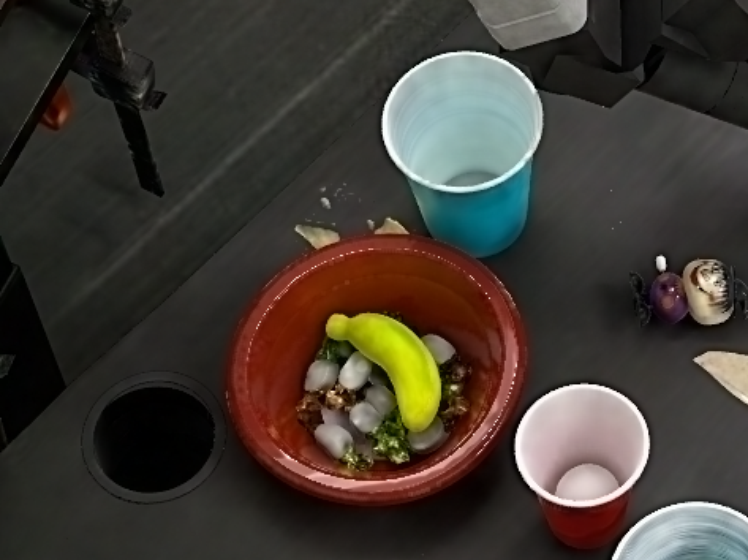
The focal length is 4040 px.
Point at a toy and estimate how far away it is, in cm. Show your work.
Pixel: (707, 288)
Edge pixels: (632, 293), (746, 286)
Size in the image = sqrt((746 - 632)**2 + (293 - 286)**2) = 114 px
Physical size ~ 6.9 cm
Depth = focal length * physical size / size in the image = 4040 * 6.9 / 114 = 244.5 cm
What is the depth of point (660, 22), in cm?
231.5
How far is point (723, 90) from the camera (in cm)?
236.6
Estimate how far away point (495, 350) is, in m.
2.409
